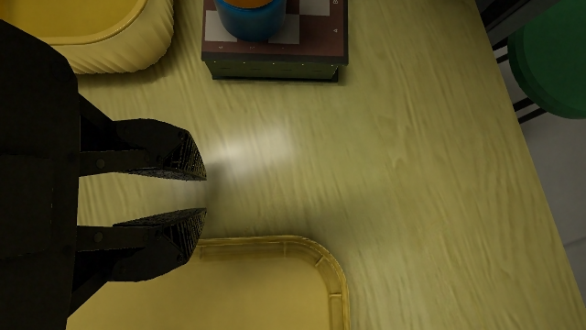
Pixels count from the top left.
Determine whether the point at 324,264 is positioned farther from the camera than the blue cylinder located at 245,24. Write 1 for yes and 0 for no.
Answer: 1
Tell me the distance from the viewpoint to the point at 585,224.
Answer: Close to 41.0 inches.
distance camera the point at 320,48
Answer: Around 8.3 inches.
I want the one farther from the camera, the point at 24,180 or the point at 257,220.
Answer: My answer is the point at 257,220.
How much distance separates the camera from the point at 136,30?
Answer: It's 7.7 inches away.
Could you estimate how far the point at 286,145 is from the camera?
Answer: Roughly 9.5 inches.
